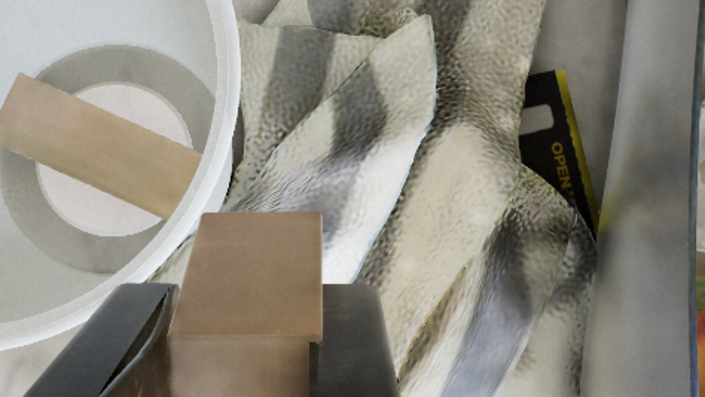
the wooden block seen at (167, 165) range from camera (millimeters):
309
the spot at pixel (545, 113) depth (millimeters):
329
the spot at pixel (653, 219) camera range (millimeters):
244
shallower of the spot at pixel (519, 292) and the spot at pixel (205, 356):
spot at pixel (205, 356)
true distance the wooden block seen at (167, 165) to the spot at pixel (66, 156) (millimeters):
34
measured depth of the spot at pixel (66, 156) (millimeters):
308
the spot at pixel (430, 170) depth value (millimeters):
276
